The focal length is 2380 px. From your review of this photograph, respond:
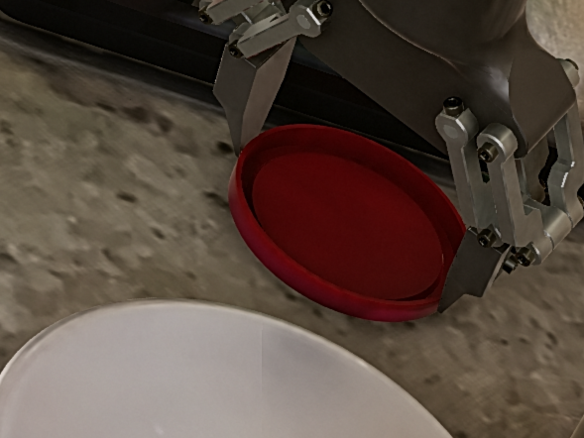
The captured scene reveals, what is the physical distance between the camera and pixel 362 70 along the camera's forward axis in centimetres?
67.2

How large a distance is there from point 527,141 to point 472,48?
0.032 meters

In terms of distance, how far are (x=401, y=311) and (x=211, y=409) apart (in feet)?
0.404

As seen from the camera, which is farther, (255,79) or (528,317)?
(528,317)

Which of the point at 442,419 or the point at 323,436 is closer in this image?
the point at 323,436

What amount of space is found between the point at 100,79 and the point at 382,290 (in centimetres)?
11.5

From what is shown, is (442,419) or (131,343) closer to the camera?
(131,343)

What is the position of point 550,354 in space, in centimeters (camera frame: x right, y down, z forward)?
(8.2, 4.3, 75.4)

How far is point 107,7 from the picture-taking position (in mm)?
754

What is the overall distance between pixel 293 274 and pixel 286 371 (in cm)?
8.3

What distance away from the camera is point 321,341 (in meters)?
0.658

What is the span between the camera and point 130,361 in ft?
2.040

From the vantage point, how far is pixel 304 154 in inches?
30.48

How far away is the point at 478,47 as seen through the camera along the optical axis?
0.633 m

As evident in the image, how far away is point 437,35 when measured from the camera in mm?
625

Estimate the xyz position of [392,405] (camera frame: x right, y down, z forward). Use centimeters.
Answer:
(2.7, 5.1, 65.0)

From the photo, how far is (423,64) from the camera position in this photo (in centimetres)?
65.2
